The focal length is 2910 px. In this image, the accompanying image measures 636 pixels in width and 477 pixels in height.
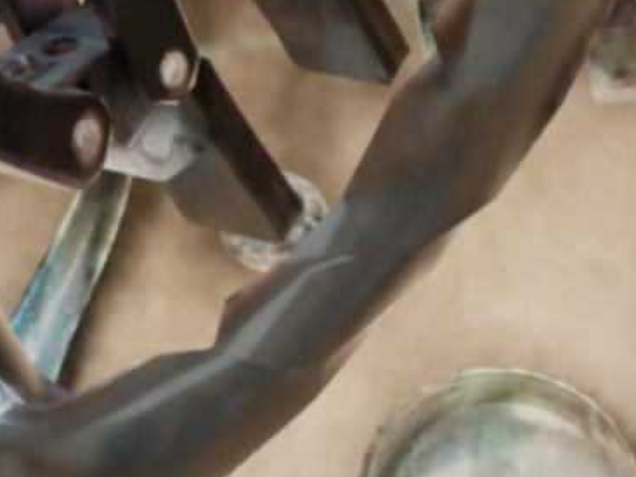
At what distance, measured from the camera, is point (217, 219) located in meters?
0.461

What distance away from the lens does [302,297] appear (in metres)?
0.222

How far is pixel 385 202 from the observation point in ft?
0.709

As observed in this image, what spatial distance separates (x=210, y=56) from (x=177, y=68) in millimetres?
89

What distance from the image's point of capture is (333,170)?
0.500 metres

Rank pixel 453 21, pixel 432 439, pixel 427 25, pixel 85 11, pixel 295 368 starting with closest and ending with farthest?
1. pixel 453 21
2. pixel 295 368
3. pixel 85 11
4. pixel 432 439
5. pixel 427 25

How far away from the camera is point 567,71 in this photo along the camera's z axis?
0.666ft

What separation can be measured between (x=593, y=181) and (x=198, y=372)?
0.273 m

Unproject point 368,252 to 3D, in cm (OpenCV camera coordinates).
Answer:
(0.4, 0.1, 21.9)

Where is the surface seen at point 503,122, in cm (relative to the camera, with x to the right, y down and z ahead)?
(1.3, -0.8, 20.7)

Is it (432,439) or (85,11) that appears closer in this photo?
(85,11)

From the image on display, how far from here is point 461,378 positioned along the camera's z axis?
0.465 meters

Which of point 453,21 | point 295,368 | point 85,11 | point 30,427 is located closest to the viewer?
point 453,21

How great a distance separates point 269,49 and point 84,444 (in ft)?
0.907

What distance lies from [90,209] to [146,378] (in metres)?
0.253

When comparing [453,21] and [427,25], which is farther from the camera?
[427,25]

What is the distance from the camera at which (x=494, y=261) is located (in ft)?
1.608

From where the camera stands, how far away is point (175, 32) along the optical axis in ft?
1.385

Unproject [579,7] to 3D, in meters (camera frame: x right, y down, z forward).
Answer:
(0.017, -0.015, 0.194)

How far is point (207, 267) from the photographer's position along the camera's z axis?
49.2 centimetres

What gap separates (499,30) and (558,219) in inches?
11.71

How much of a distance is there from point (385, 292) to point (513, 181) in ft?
0.915

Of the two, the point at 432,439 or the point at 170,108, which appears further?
the point at 432,439
